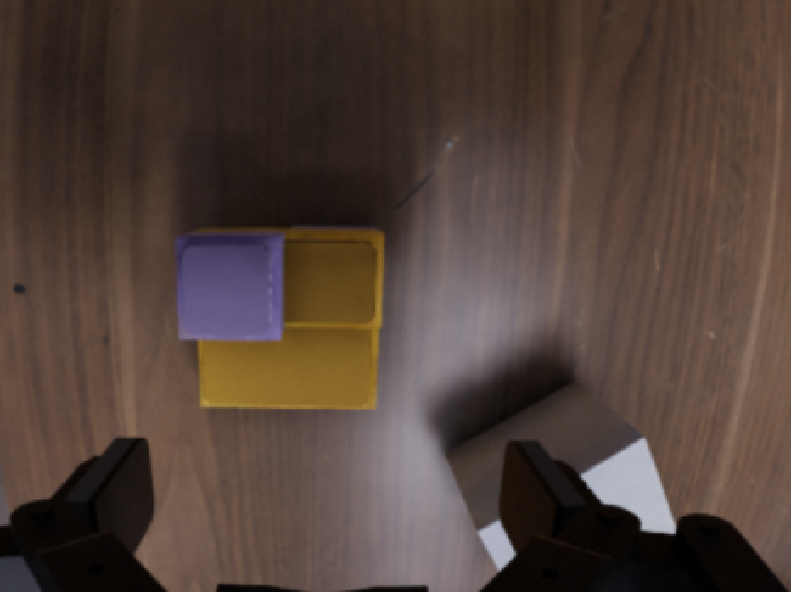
Estimate the sideways and vertical offset of the purple toy brick at column 243, row 277 from the gripper's line of sight. Give it in inches. Answer in a sentence. In its own frame, the gripper should go toward the purple toy brick at column 243, row 277 by 1.0 in to the left and 1.7 in up.
From the fingertips, how would one move along the gripper's axes to arrive at point column 119, row 87, in inches? Answer in a sentence. To bring the fingertips to point column 119, row 87, the gripper must move 3.2 in to the left, 4.4 in up and 4.0 in forward.
Does point column 304, row 443 lie closer than 10 in to the tips of the claw? Yes.
From the wrist cam's point of view, where is point column 133, row 160 relative to the gripper's aim, horizontally and vertically, in inches? Answer in a sentence. To face point column 133, row 160 head-on, the hand should translate 3.0 in to the left and 3.2 in up.
